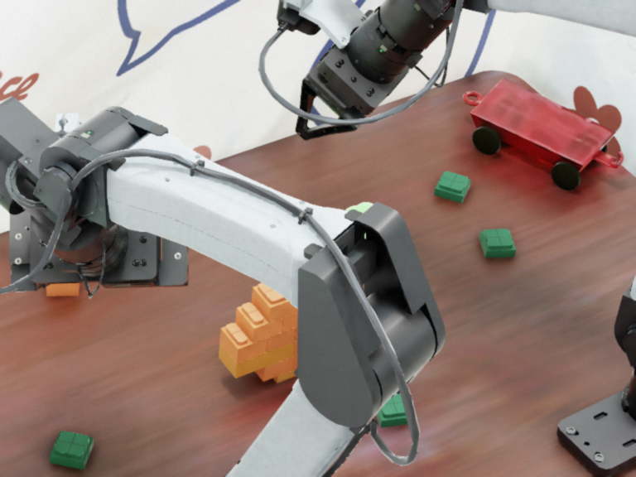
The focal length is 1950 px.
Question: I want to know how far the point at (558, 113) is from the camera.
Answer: 2.13 m

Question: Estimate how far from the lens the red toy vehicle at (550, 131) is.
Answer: 2.10 m

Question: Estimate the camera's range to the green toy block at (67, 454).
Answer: 1.73 m

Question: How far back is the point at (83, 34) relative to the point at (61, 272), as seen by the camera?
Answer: 0.26 m

